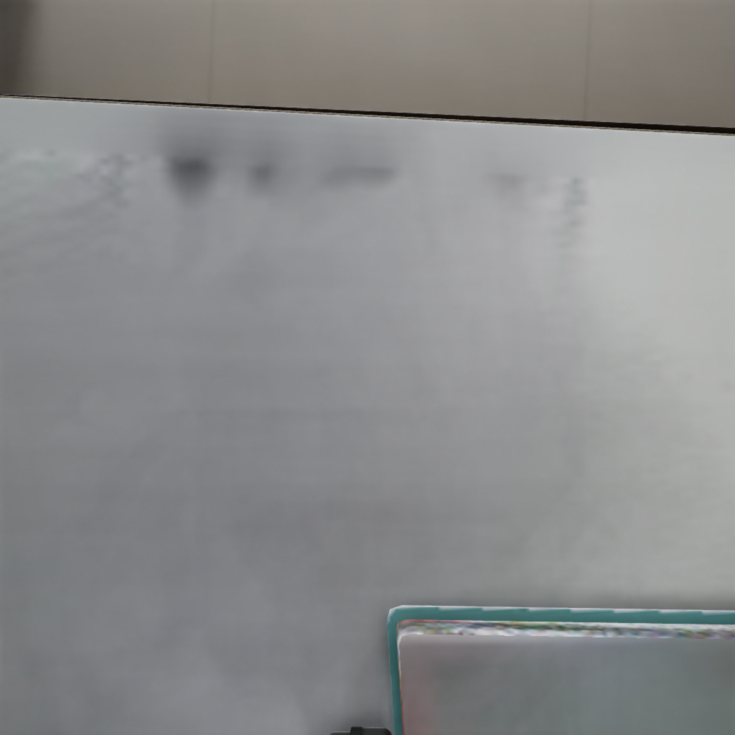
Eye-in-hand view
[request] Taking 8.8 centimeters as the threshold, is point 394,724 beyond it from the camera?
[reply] Yes.
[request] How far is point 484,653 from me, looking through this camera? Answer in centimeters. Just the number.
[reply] 15.1
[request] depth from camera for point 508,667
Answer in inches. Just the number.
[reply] 6.0
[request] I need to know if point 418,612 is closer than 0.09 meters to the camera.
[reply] No.
